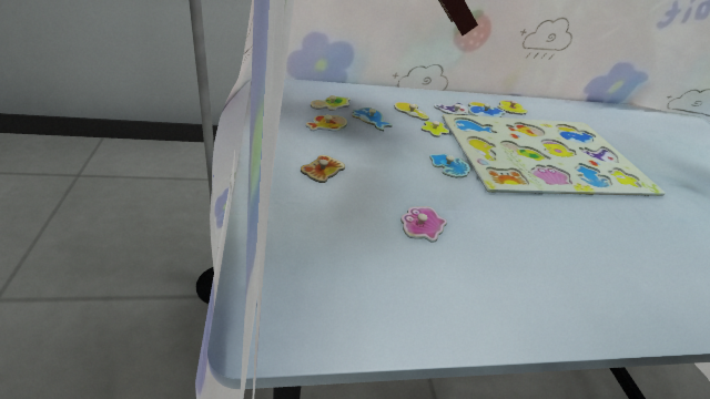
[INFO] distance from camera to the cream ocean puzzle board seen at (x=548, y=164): 65.8 centimeters.
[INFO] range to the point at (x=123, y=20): 156.9 centimeters.
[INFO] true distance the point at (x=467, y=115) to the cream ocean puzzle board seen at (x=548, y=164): 17.4 centimeters.
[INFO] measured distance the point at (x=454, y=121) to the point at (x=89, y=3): 150.6 centimeters.
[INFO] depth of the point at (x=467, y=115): 76.0 centimeters.
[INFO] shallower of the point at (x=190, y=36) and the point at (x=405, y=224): The point at (x=405, y=224).
